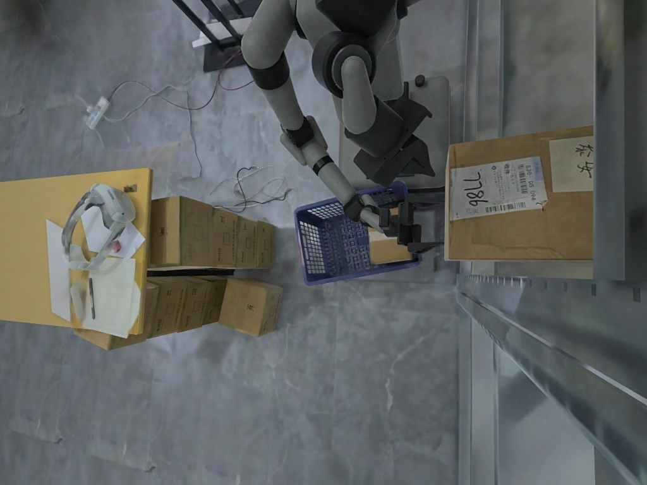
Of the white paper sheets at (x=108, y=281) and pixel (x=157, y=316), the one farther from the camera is pixel (x=157, y=316).
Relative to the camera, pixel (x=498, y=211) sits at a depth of 45.3 cm.
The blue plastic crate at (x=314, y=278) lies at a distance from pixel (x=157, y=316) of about 68.4 cm.
